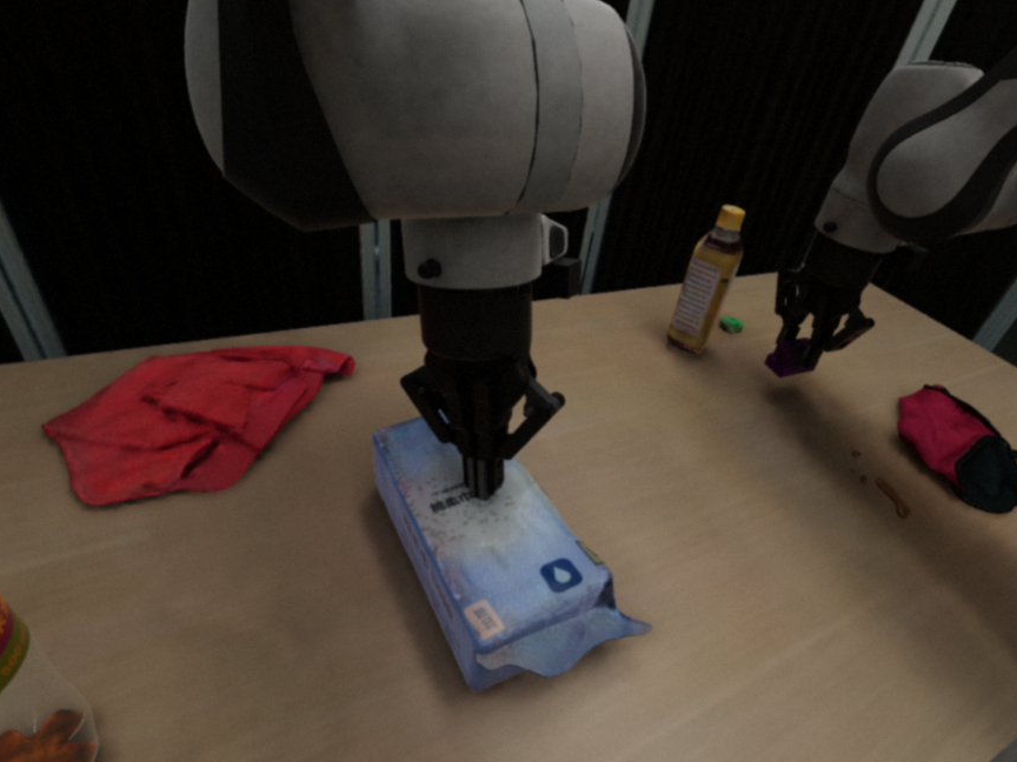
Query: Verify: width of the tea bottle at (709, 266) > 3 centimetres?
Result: Yes
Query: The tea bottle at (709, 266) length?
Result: close to 17.9 centimetres
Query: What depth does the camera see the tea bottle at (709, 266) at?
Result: I'd say 68.6 centimetres.
